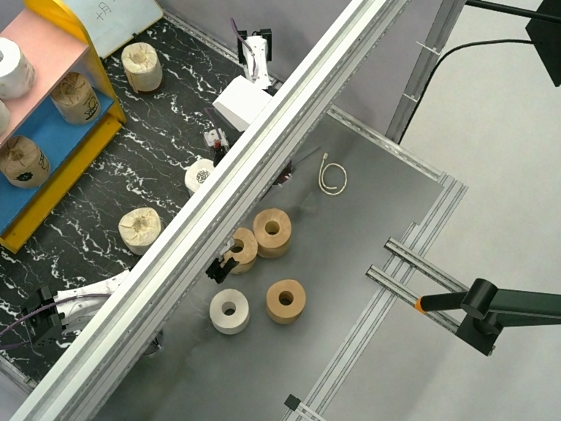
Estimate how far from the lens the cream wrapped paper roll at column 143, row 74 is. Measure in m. 1.82 m.
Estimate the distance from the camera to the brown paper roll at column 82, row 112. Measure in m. 1.66 m.
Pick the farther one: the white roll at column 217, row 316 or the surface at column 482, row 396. The surface at column 482, row 396.
